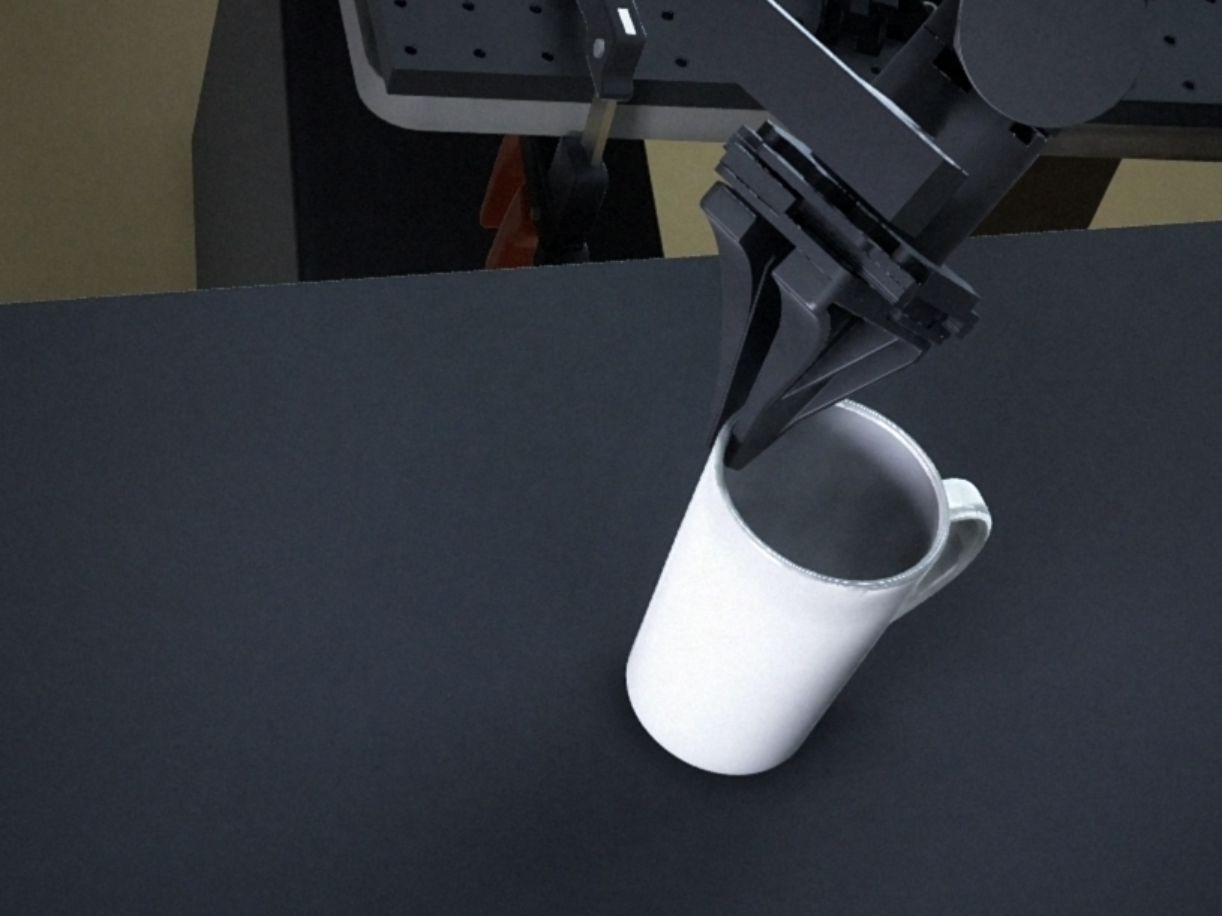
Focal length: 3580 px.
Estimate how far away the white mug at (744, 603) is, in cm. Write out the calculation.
True span ≈ 14.2 cm
Edge pixels: (638, 718), (904, 432)
Span in pixels = √((904 − 638)² + (718 − 432)²) = 391 px
Distance from the camera = focal length × true span ÷ span in pixels = 3580 × 14.2 ÷ 391 = 130.0 cm
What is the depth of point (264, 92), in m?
2.116
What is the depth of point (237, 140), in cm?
221.9
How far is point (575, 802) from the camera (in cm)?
125.7
